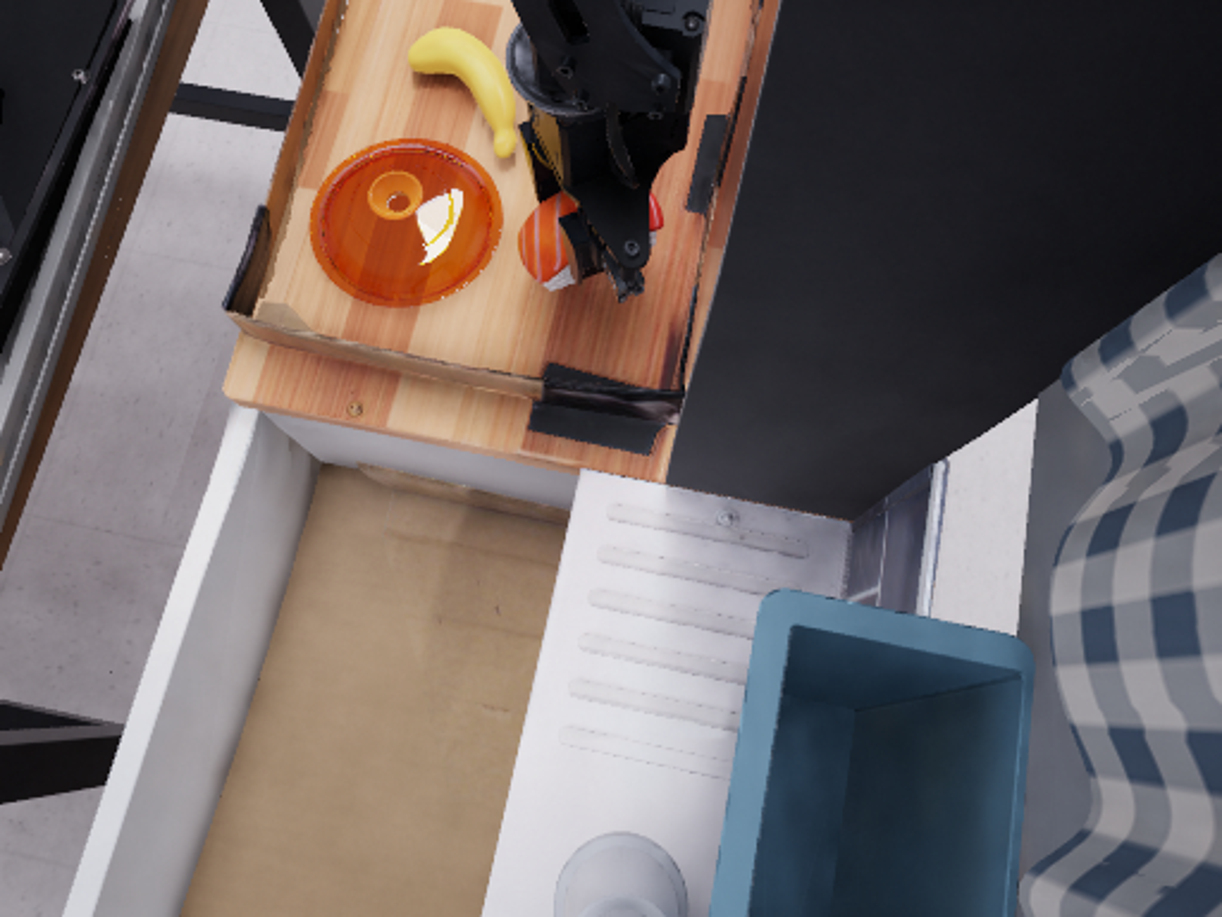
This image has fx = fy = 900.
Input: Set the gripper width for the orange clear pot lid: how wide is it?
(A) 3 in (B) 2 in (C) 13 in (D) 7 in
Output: A
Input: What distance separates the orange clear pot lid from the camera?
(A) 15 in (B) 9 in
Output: A
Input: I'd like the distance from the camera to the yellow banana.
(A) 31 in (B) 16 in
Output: B
